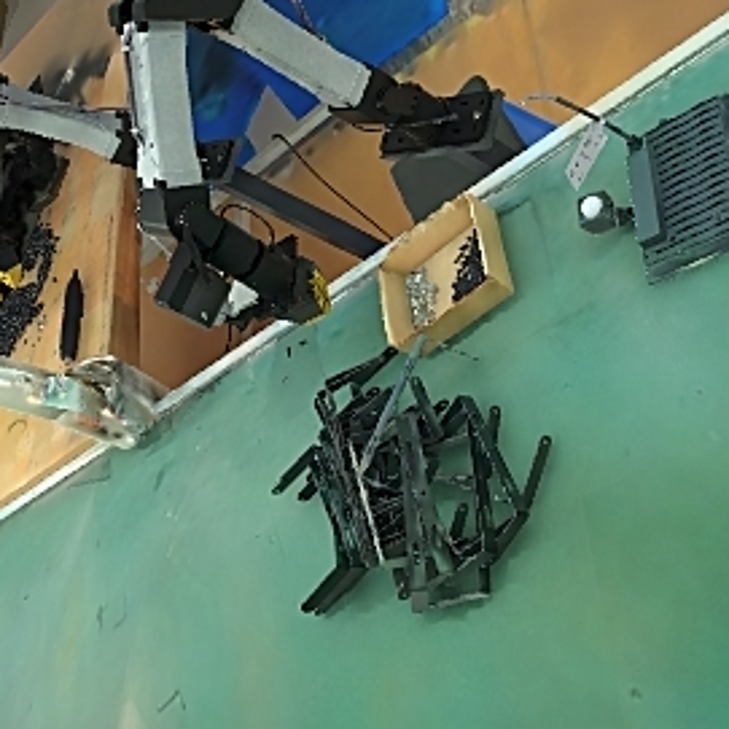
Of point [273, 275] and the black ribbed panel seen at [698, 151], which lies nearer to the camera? The black ribbed panel seen at [698, 151]
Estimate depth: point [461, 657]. 1.16 meters
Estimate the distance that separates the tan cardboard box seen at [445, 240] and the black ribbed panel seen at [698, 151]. 0.37 meters
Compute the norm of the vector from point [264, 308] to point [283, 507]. 0.28 meters
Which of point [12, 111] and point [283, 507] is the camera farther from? Point [12, 111]
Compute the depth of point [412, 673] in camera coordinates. 1.21 meters
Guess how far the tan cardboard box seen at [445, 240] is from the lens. 1.37 meters
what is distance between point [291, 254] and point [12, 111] 0.67 meters
